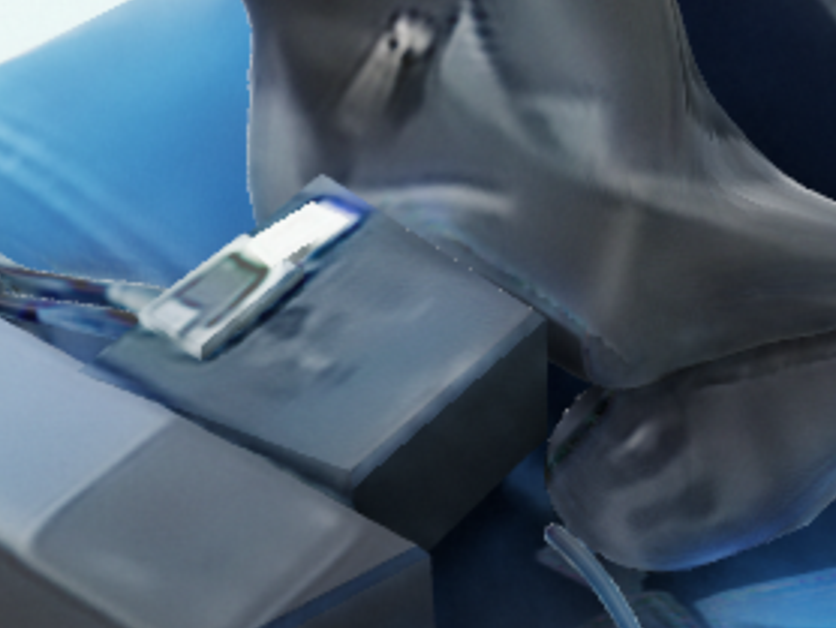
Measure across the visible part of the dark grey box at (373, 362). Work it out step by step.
Actual span ≈ 9.5 cm
Edges: (195, 270), (535, 447)
Span in pixels = sqrt((535 - 195)^2 + (447 - 270)^2) = 383 px
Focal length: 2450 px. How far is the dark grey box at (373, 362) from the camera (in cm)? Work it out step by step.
Distance = focal length * actual span / span in pixels = 2450 * 9.5 / 383 = 60.8 cm
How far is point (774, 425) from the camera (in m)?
0.61
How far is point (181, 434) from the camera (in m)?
0.56
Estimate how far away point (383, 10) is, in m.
0.66
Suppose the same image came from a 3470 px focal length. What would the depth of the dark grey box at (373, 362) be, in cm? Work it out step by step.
Distance = focal length * actual span / span in pixels = 3470 * 9.5 / 383 = 86.1 cm
